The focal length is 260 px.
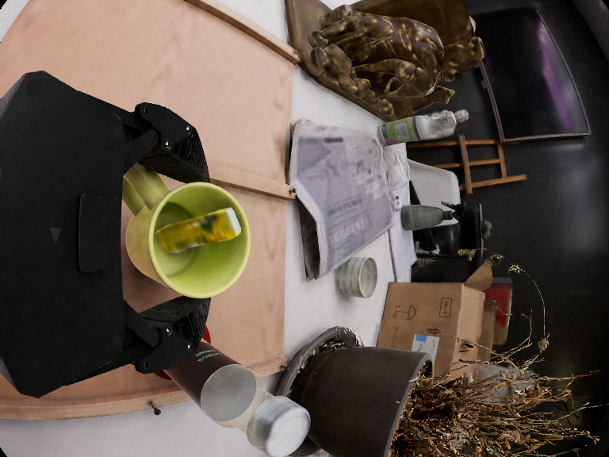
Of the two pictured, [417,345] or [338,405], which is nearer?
[338,405]

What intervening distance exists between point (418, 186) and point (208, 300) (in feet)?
5.662

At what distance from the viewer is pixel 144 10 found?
210mm

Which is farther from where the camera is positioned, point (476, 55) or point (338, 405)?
point (476, 55)

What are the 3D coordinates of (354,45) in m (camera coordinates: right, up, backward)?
(0.109, 0.396, -0.455)

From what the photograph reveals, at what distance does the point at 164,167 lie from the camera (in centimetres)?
13.6

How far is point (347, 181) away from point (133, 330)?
50.3 cm

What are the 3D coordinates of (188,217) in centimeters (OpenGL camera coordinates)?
(-11.6, 1.1, -24.0)

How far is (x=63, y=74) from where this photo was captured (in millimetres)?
153

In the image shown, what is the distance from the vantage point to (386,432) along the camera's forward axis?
0.246m

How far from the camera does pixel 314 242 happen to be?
0.457 metres

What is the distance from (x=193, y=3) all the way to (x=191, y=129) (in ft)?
1.060

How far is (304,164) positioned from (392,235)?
408 millimetres

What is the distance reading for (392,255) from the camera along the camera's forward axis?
713mm

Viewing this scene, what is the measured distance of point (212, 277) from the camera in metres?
0.194

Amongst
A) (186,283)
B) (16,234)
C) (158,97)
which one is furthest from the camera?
(158,97)

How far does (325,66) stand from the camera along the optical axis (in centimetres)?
43.4
